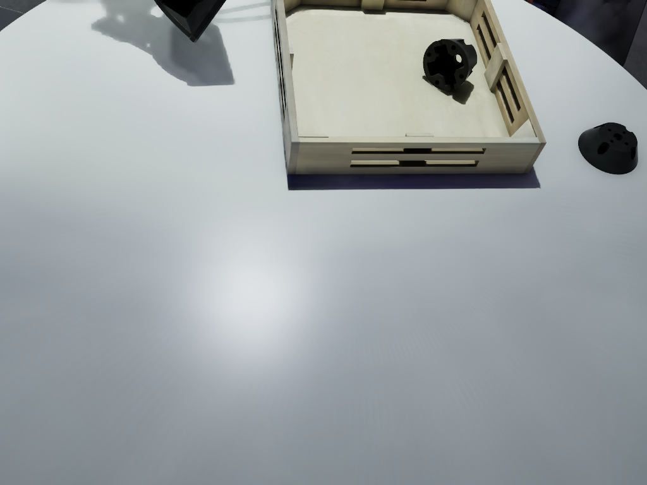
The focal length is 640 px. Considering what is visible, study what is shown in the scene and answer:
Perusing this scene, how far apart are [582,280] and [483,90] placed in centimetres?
27.9

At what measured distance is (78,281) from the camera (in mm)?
597

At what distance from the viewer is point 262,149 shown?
71.4 centimetres

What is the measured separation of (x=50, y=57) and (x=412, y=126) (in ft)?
1.42

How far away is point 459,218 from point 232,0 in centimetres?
42.6

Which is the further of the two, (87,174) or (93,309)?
(87,174)

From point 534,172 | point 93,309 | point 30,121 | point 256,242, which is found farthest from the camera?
point 534,172

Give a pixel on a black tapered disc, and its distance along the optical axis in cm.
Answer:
(613, 153), 75.0 cm

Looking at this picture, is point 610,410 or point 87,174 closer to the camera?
point 610,410

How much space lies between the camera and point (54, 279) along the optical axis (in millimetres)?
595

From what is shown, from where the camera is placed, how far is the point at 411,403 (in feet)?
1.88

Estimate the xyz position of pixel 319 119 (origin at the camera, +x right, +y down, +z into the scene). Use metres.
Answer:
(-0.005, -0.143, 0.748)

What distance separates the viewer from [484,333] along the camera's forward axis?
62.1 centimetres

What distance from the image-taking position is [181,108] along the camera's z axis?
0.73 metres

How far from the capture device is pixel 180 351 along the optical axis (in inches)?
22.53

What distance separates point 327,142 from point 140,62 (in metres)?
0.27

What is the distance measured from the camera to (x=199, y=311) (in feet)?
1.96

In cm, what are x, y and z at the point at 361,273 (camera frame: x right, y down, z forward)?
(3.8, 3.1, 64.1)
